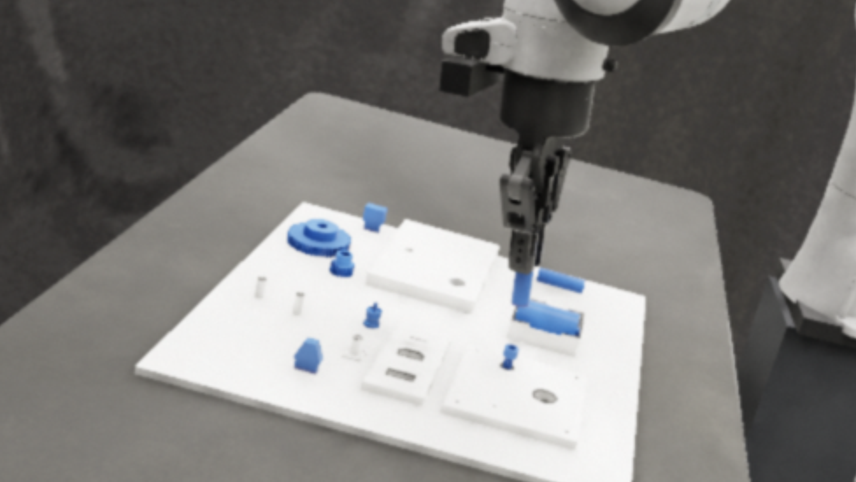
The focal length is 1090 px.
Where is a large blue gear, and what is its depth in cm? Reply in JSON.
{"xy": [306, 239], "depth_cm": 106.9}
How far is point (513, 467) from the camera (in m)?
0.82
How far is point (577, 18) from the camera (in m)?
0.74
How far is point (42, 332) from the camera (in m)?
0.84
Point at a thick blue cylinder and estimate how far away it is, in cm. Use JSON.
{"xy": [537, 321], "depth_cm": 100.2}
